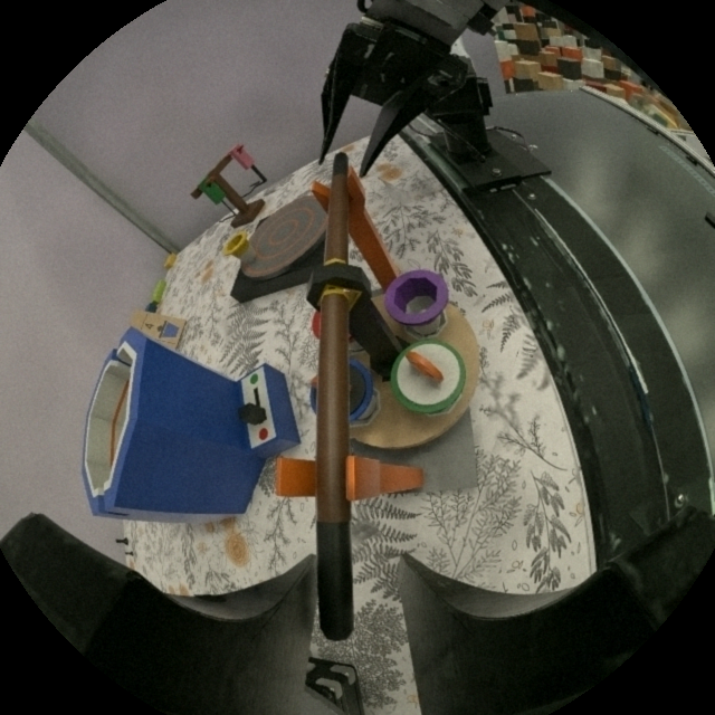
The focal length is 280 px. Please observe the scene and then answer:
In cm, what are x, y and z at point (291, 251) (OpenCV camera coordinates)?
(-8.7, -13.8, 34.0)

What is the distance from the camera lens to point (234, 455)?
23.1 cm

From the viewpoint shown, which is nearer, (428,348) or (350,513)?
(350,513)

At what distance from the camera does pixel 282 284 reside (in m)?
0.355

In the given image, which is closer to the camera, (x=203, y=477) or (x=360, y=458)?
(x=360, y=458)

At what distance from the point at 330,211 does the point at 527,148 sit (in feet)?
1.230

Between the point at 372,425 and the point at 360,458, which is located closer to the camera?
the point at 360,458

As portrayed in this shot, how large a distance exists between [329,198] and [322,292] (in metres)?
0.087

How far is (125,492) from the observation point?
0.140m

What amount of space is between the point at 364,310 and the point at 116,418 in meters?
0.330

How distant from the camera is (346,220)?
15.3 centimetres

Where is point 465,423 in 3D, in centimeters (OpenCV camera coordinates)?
(8.3, 5.1, 20.0)

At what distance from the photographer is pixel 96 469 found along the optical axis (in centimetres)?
18.6

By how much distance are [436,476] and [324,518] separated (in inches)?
5.32

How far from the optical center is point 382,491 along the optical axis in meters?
0.114

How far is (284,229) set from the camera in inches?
14.78

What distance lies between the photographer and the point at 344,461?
93 millimetres
